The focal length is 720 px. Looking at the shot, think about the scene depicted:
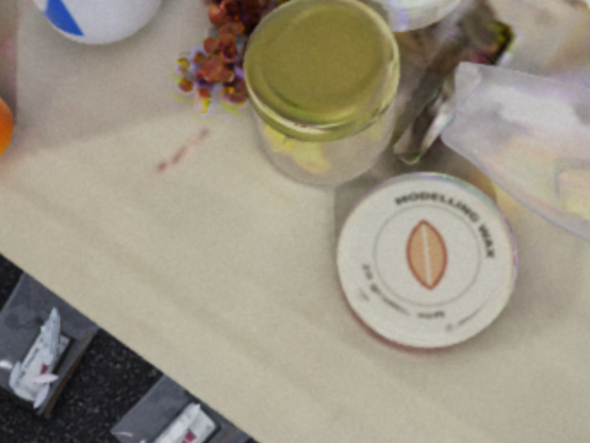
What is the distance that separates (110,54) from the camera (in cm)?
26.1

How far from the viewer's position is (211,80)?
0.247 meters

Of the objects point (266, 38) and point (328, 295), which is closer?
point (266, 38)

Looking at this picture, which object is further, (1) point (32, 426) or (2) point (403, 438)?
(1) point (32, 426)

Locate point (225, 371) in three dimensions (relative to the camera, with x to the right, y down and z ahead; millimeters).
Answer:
(-21, 46, 223)

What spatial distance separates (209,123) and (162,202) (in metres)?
0.033

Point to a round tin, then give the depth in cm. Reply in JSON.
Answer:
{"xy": [454, 266], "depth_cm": 20.9}

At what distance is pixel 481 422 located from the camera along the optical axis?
8.39 inches

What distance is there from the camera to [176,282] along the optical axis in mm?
233

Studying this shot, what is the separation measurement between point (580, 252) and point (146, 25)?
169mm

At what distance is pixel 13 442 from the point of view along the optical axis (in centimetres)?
55.1

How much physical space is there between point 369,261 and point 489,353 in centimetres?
4.7

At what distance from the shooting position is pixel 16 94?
259 millimetres

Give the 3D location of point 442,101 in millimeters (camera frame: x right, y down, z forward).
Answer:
(46, -38, 230)

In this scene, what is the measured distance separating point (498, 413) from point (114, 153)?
0.493ft

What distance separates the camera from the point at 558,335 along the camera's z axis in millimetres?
219

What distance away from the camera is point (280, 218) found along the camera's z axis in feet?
0.778

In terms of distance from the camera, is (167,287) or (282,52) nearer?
(282,52)
